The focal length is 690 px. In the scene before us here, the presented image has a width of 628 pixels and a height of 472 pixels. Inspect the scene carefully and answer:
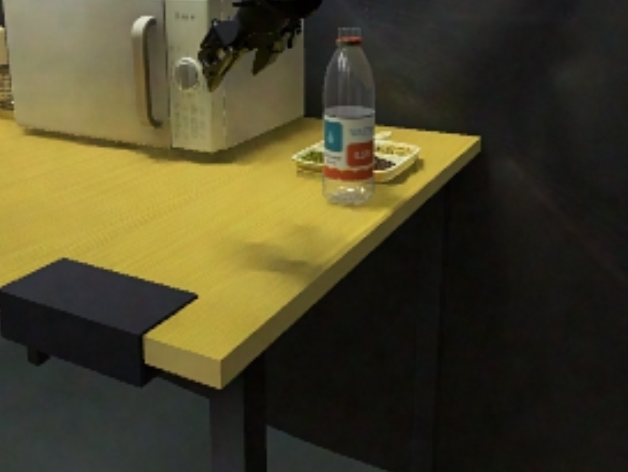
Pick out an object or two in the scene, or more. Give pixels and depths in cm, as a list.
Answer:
- clear water bottle (341,120): 83.0 cm

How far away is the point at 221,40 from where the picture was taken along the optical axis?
2.088 feet

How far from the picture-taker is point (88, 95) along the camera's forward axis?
110.6 centimetres

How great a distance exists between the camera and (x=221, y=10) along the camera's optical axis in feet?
3.215

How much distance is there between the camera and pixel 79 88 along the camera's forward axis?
3.644 ft

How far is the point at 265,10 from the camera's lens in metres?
0.598

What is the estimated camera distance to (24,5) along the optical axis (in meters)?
1.106

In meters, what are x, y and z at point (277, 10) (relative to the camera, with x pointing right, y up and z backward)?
(-0.034, 0.199, -0.571)

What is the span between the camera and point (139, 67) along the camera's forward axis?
99.7 cm

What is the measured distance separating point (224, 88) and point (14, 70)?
1.371ft

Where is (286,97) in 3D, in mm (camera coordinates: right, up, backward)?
(-53, 255, -1203)

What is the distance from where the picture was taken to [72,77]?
1.109 m
